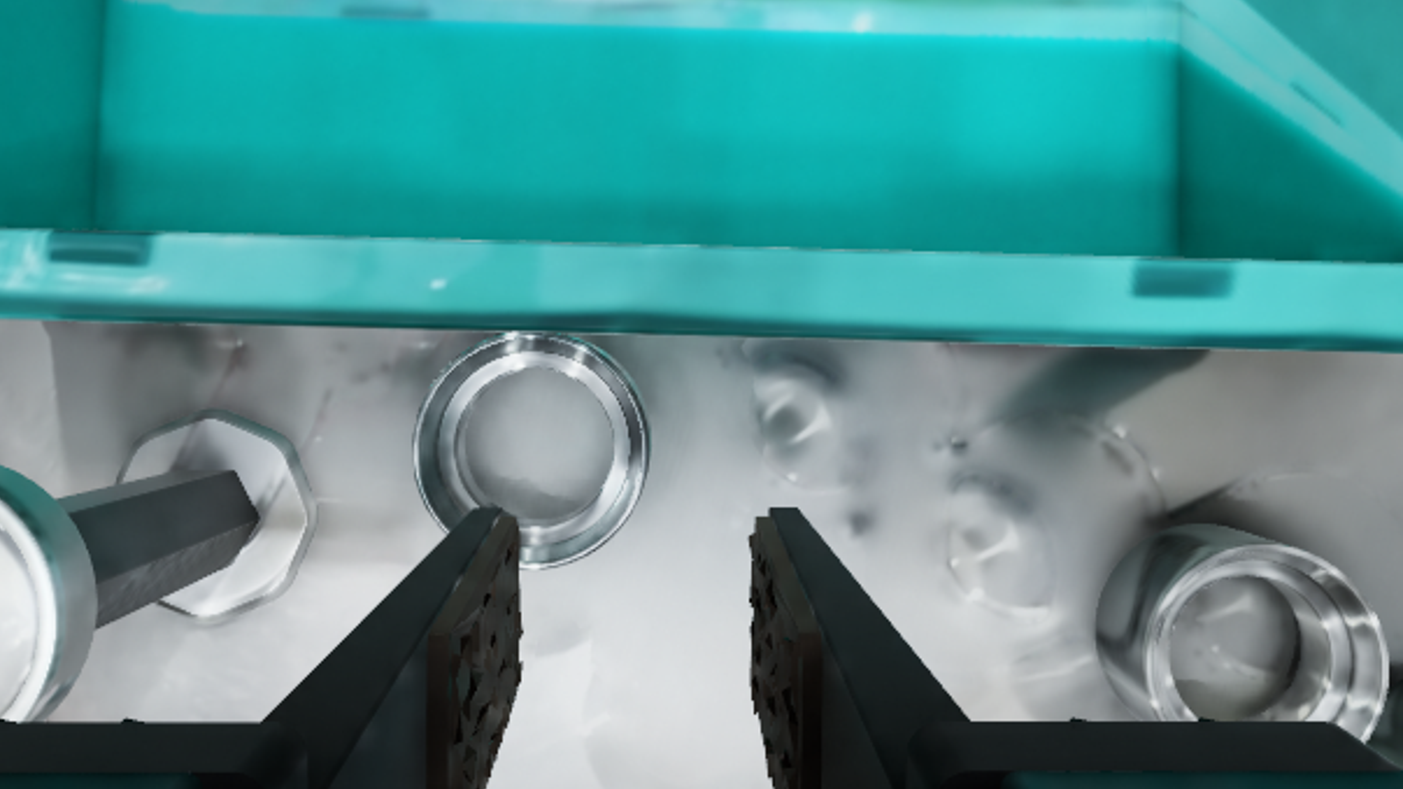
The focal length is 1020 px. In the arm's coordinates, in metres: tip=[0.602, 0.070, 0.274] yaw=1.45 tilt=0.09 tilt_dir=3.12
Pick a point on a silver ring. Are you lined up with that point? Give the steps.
Silver ring: at (1332, 641)
Spot straight below the gripper: (655, 453)
Error right in the picture ≈ 0.212 m
Error up in the picture ≈ -0.056 m
Picture right, in the arm's axes = (cos(yaw), sin(yaw)) = (cos(1.45), sin(1.45)) = (0.121, 0.993)
Picture up, in the arm's axes = (-sin(yaw), cos(yaw)) = (-0.993, 0.121)
Move = error right * picture right + error up * picture up = 0.212 * (0.121, 0.993) + (-0.056) * (-0.993, 0.121) = (0.081, 0.204) m
New position = tip + move = (0.602, 0.070) + (0.081, 0.204) = (0.683, 0.274) m
Distance to move = sqrt(0.081^2 + 0.204^2) = 0.219 m
Lined up (within 0.02 m)? 0.219 >= 0.02, so no
